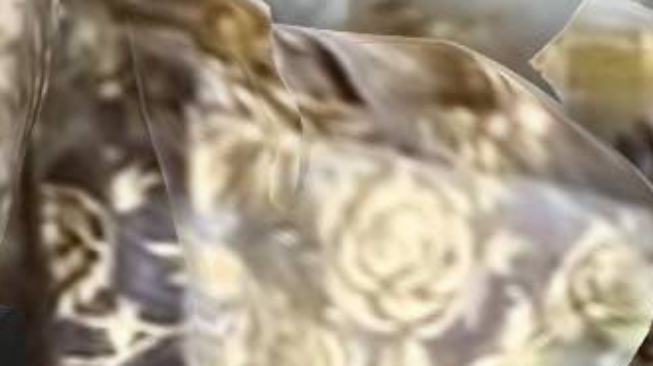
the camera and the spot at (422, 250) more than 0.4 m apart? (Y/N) N.
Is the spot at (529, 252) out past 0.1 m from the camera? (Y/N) Y.
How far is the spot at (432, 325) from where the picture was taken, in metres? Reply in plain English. Somewhere near 0.174 m.
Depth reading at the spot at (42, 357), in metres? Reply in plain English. About 0.204 m from the camera.
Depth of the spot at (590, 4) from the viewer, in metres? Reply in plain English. About 0.183 m from the camera.
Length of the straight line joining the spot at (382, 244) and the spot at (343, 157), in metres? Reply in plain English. About 0.015 m.
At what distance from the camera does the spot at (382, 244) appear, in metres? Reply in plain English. The camera is 0.175 m from the spot at (382, 244).
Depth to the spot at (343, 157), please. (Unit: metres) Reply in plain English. I'd say 0.175 m.
